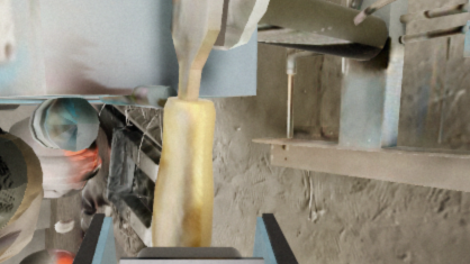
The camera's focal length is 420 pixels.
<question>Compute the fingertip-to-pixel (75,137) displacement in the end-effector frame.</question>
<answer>Roughly 5.3 cm left, 2.6 cm up and 5.3 cm forward.</answer>
